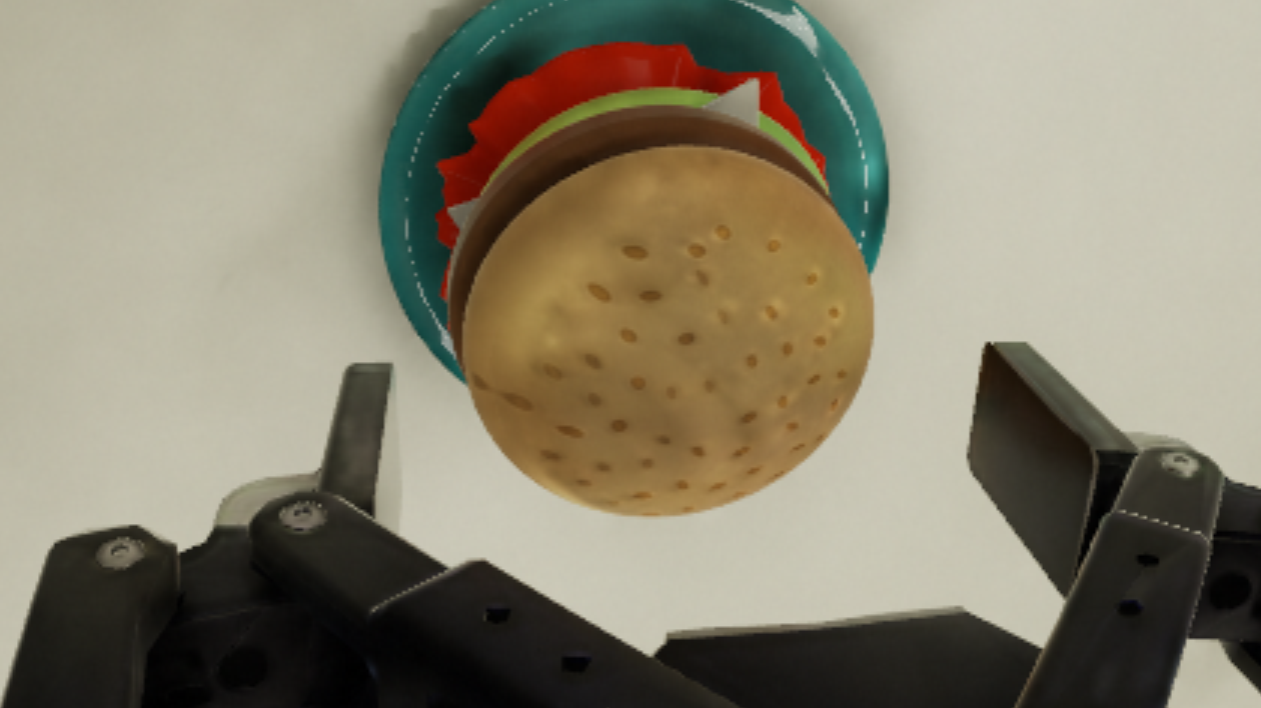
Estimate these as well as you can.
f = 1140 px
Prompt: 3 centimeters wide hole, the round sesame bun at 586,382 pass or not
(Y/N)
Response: N.

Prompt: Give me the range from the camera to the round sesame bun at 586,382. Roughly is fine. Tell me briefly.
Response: Looking through the camera, the round sesame bun at 586,382 is about 16 centimeters away.

